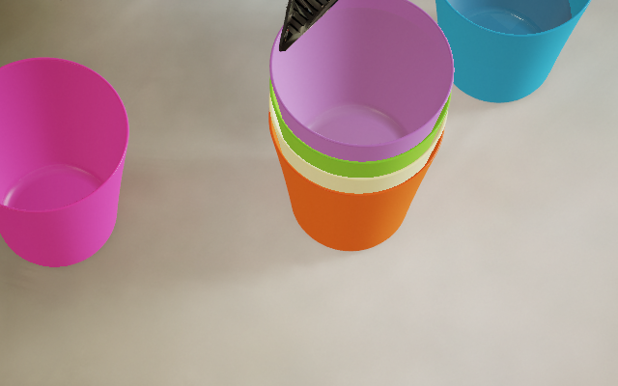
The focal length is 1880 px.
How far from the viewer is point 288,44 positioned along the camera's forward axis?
772mm

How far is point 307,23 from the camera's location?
0.77 meters

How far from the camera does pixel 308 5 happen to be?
76.4cm

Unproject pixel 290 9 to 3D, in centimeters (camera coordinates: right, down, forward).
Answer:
(-0.8, -7.5, 76.6)

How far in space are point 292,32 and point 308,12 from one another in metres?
0.01

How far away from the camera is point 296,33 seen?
30.30 inches

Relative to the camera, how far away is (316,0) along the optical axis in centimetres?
76.4

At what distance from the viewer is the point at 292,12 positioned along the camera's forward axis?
2.514 ft

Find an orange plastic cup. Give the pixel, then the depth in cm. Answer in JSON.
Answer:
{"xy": [318, 219], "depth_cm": 86.5}

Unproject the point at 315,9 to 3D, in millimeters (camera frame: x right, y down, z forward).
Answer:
(3, -75, 766)

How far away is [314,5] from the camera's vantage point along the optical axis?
76.3 centimetres

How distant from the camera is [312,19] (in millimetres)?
766
